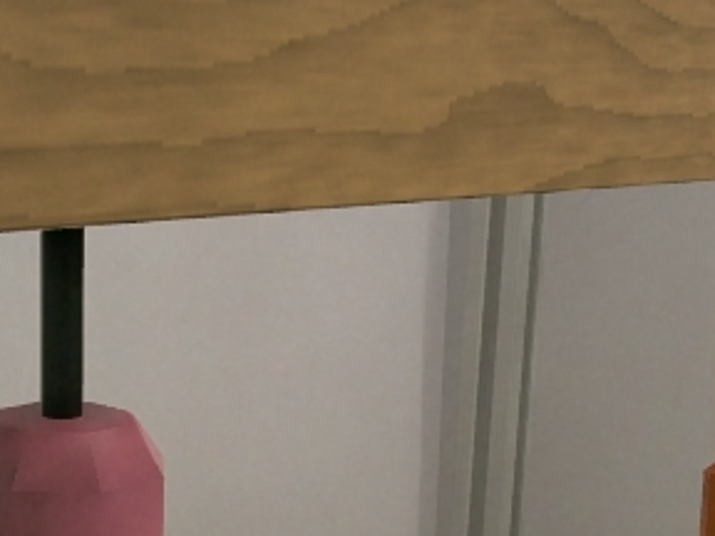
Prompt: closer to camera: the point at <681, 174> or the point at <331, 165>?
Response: point at <331, 165>

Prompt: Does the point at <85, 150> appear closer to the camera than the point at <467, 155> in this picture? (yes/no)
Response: Yes

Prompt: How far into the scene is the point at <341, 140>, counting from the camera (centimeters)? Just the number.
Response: 8.4

